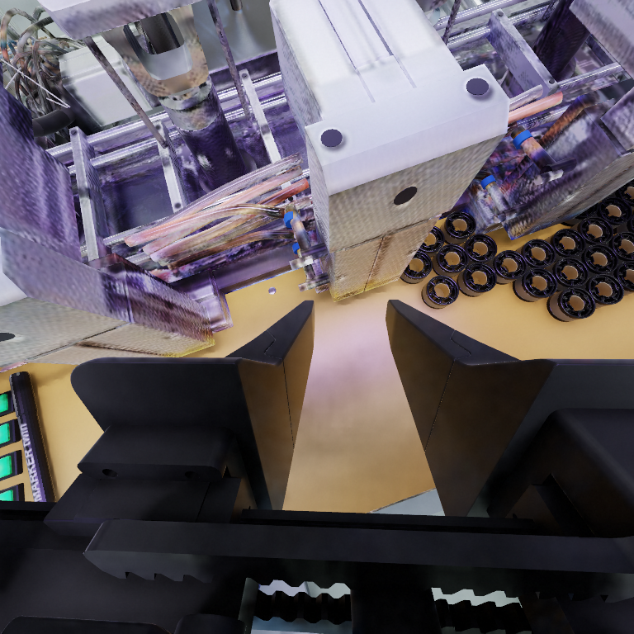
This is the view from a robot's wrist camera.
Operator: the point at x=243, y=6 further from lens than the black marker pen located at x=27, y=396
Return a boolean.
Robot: true
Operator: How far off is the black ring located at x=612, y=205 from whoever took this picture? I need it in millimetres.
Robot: It's 221 millimetres away.
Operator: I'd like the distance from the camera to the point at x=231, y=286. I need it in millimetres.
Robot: It's roughly 225 millimetres from the lens.
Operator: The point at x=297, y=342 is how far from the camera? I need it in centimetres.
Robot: About 8 centimetres.
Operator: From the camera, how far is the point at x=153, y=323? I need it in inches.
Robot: About 5 inches.
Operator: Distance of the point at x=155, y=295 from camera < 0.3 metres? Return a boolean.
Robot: true
